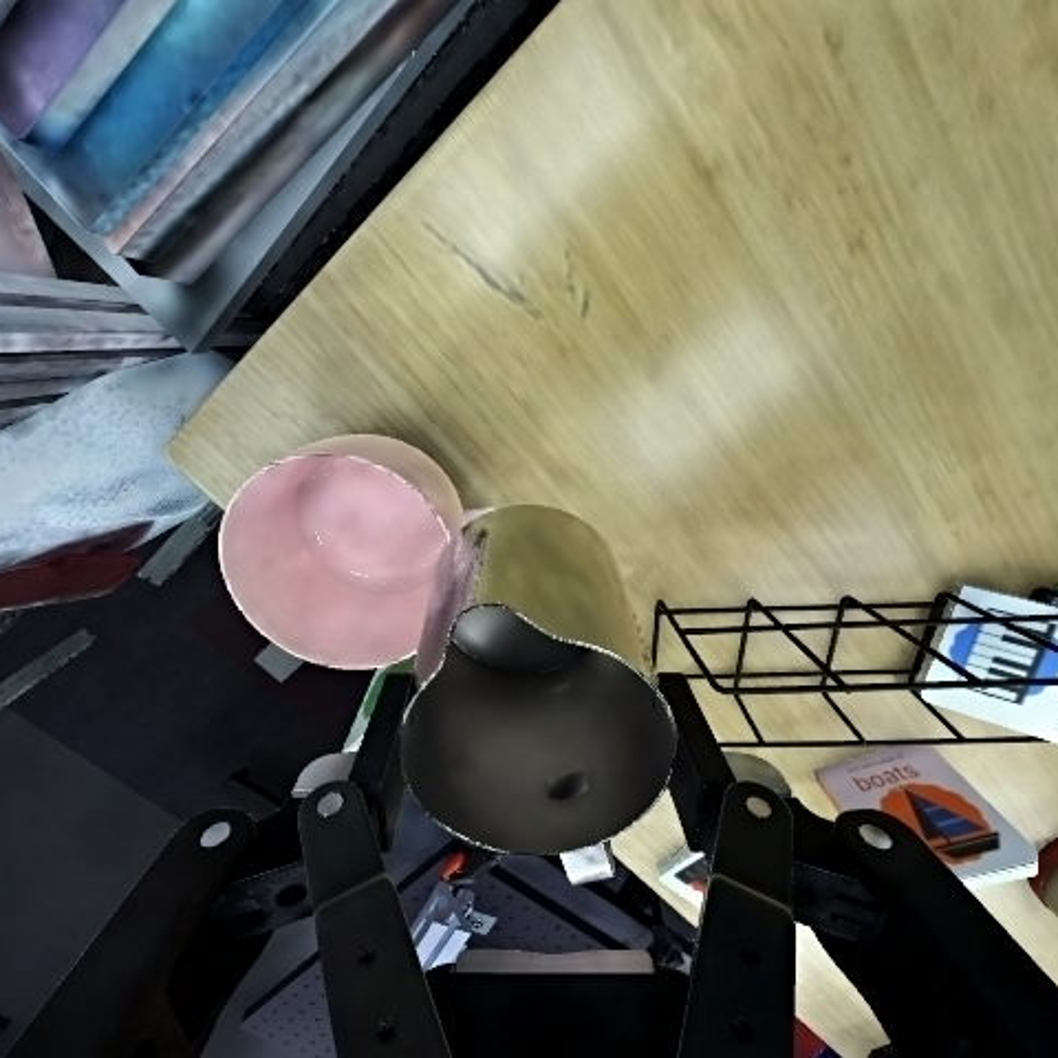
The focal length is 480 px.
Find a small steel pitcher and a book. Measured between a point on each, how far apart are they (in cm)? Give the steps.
Small steel pitcher: at (516, 765), depth ≈ 15.8 cm
Book: at (217, 164), depth ≈ 24.7 cm
Offset in the image plane ≈ 30.6 cm
Depth offset = 24.7 − 15.8 = 8.9 cm
Distance = √(offset in the image plane² + depth offset²) = √(30.6² + 8.9²) = 31.9 cm
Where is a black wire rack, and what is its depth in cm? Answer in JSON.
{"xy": [697, 631], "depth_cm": 30.1}
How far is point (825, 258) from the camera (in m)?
0.271
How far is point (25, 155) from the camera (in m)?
0.226
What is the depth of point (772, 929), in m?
0.068
